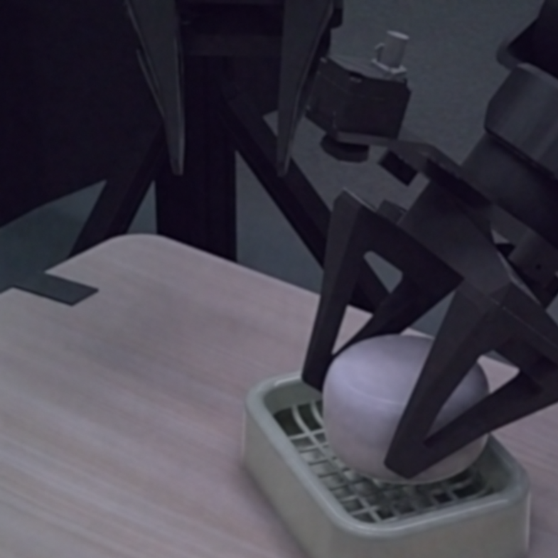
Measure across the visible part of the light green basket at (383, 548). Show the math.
Physical size ~ 12.9 cm
Edge pixels: (241, 457), (526, 552)
Apparent size = sqrt((526 - 241)**2 + (552 - 457)**2) = 300 px
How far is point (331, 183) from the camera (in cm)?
239.6
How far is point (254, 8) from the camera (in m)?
0.691
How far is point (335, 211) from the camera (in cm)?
59.2
